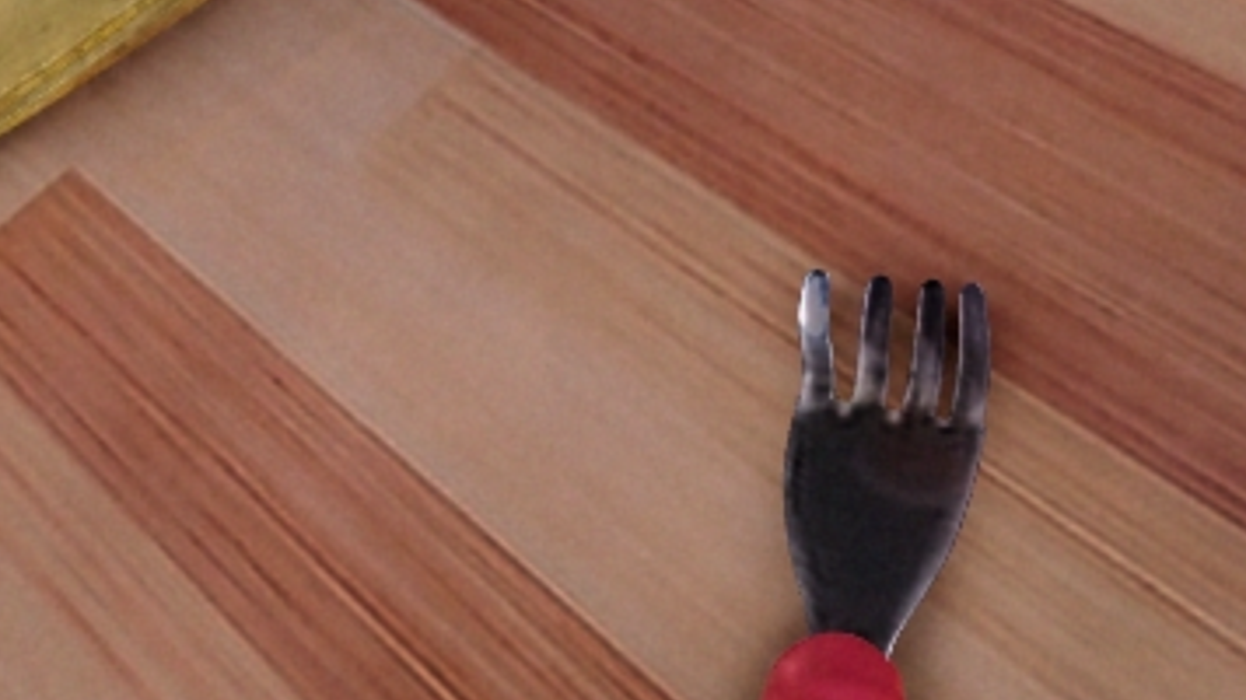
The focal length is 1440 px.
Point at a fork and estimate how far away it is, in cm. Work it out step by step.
Position in the image: (862, 519)
Opposite edges: (784, 495), (965, 514)
Span in the image = √((965 - 784)² + (514 - 495)²) = 182 px
True span ≈ 2.3 cm
Depth = focal length × true span / span in the image = 1440 × 2.3 / 182 = 18.2 cm
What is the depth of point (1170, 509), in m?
0.18
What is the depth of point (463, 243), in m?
0.22
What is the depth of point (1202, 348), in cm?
19.1
